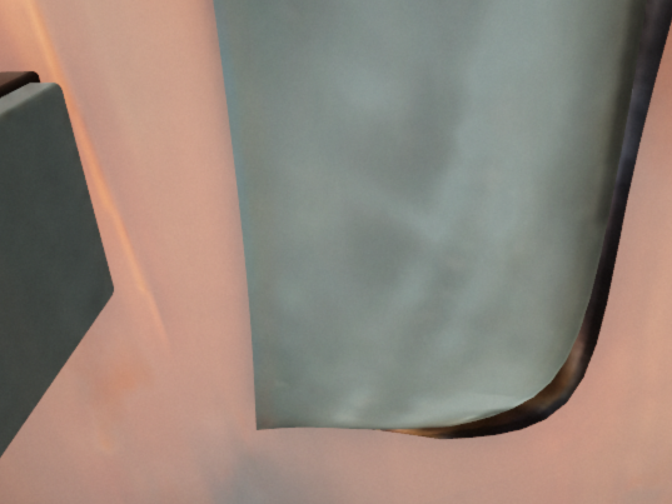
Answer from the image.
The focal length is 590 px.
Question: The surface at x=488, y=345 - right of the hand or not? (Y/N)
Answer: Y

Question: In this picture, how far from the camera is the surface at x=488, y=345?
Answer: 9 cm

